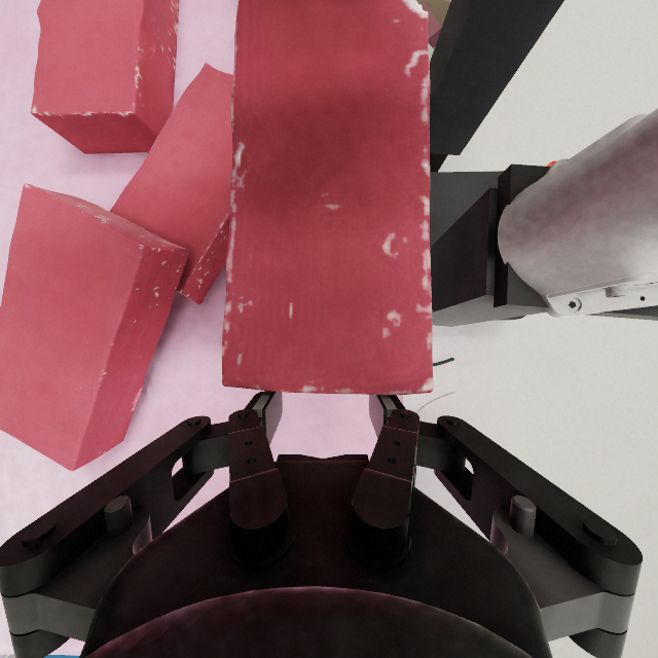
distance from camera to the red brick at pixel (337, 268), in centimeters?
12.9cm
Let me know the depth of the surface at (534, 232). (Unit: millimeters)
243mm
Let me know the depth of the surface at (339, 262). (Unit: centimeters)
12.9cm
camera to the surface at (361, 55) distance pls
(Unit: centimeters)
13.9cm
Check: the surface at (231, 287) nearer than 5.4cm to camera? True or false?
false
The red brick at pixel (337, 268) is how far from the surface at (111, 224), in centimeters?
20.3cm
